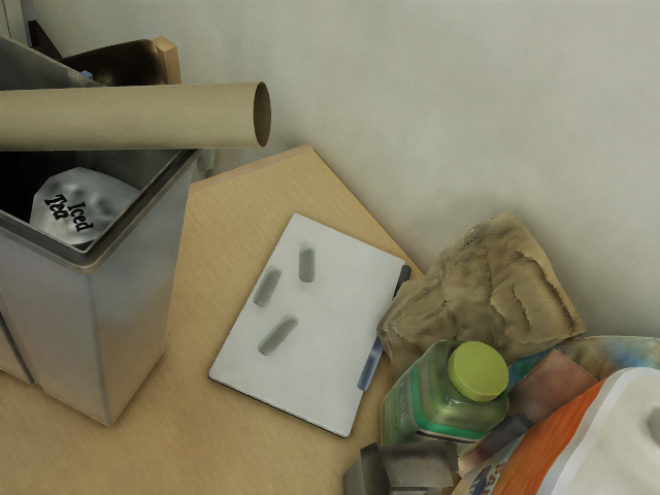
The estimated depth of the wooden chair at [171, 50] from the camera is 91.9 centimetres.
The distance from the flat white square slab at [295, 316] to the brown tube at [120, 120] is 42.9 centimetres.
In this image, the depth of the brown tube at [120, 120] is roughly 41.5 centimetres.
Between the wooden chair at [171, 50] and the spot at pixel [78, 385], the distance is 56.2 centimetres.
The distance from the camera to the flat white square slab at [295, 316] comes out to 79.0 centimetres.
The distance from the camera to the spot at pixel [466, 163] is 75.8 centimetres.
The spot at pixel [78, 385] sits 57.6 centimetres from the camera.
The distance from the spot at pixel [551, 179] to the spot at pixel [88, 403] is 56.3 centimetres.
